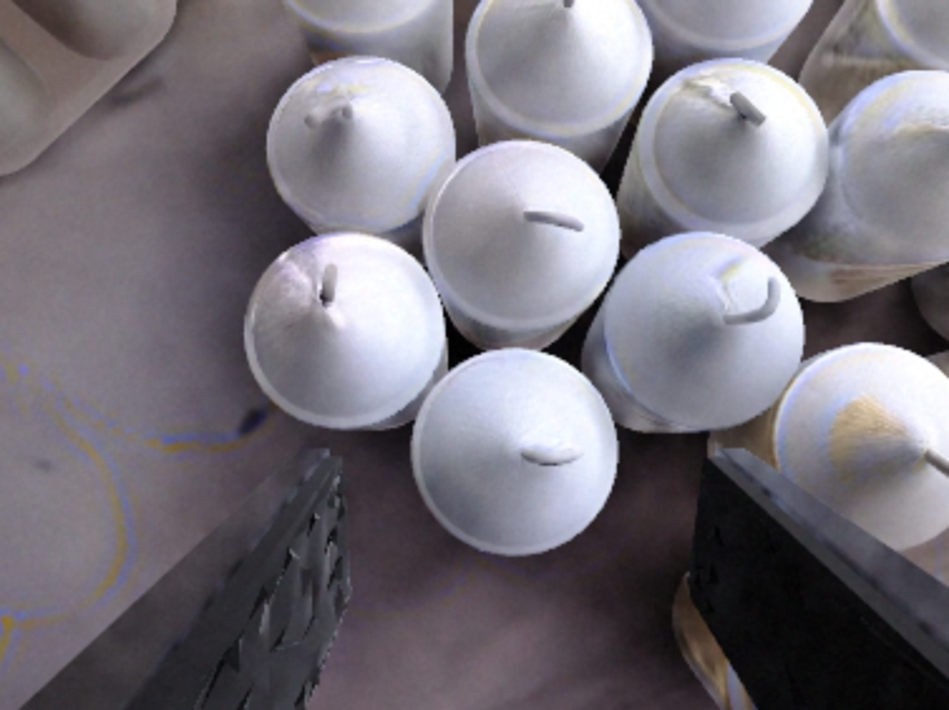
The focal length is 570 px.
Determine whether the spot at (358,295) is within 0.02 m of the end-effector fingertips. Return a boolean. false
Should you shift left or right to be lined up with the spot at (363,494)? left
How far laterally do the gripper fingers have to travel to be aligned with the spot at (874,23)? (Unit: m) 0.075 m right
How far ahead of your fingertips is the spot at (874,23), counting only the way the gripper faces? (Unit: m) 0.059 m
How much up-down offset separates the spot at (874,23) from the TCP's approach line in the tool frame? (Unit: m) 0.083 m up
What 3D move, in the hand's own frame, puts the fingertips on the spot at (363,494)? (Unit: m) 0.035 m left; 0.020 m down; 0.057 m forward
